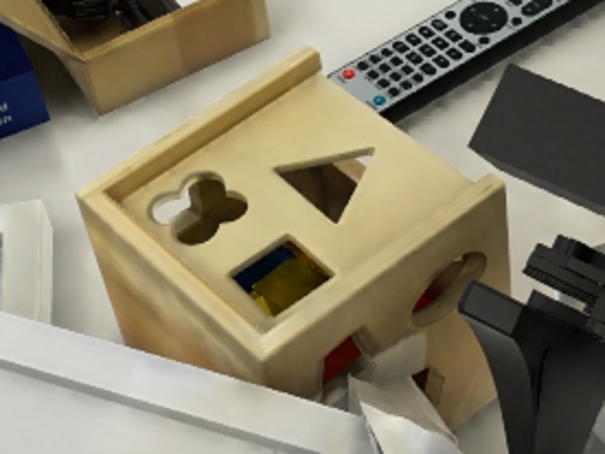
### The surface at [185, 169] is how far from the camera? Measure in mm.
757 mm

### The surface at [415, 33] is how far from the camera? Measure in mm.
967 mm

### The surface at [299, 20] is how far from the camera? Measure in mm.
1023 mm

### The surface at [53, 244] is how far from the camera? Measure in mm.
916 mm

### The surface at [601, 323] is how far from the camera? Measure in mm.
448 mm

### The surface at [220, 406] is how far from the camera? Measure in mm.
664 mm

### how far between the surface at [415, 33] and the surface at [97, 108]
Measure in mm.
197 mm

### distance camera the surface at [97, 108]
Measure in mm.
979 mm

